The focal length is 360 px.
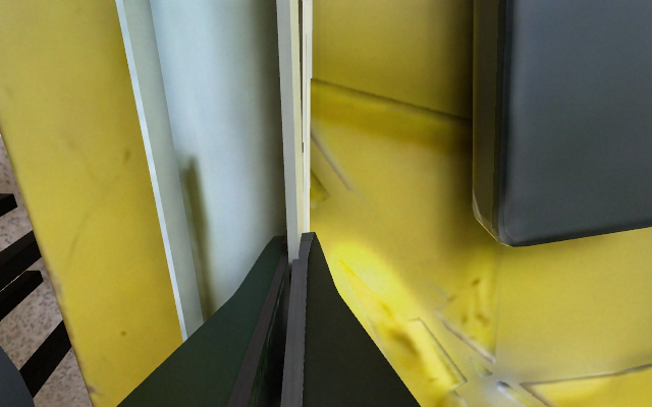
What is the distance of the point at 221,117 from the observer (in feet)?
0.304

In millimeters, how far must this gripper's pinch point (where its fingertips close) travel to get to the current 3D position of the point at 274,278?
26

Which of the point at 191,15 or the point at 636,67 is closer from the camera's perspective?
the point at 191,15

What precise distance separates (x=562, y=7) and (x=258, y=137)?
0.103 metres

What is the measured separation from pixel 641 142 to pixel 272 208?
0.441ft

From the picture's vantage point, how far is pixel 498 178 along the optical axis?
0.137 meters

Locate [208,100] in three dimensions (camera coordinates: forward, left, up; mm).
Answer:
(91, 30, 26)

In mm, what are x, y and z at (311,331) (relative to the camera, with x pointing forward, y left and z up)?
(61, 2, -22)

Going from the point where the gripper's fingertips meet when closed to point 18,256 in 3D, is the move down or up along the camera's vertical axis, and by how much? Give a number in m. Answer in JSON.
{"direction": "down", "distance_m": 0.056}

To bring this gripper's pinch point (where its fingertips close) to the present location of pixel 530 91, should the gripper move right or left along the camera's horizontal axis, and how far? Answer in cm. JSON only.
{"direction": "right", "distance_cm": 7.7}

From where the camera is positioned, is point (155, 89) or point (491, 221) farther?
point (491, 221)

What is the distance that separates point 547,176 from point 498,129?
2.7cm

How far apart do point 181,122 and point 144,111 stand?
0.045 ft

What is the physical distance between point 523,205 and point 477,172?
0.077ft

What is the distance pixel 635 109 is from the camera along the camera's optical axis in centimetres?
12.6

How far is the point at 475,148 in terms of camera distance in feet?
0.502

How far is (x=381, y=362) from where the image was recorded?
0.055 m

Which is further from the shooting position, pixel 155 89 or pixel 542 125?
pixel 542 125

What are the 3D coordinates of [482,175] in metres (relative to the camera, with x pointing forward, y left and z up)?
(0.150, -0.065, 0.012)

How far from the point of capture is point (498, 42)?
12.1 cm

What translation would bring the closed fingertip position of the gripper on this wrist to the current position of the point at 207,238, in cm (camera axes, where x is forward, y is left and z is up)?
(0.5, 2.7, 1.0)

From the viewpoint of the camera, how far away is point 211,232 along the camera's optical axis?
0.346 feet

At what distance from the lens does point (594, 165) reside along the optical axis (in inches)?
5.27

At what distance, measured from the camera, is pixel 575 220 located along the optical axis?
14.3cm

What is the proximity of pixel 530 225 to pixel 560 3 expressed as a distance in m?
0.077
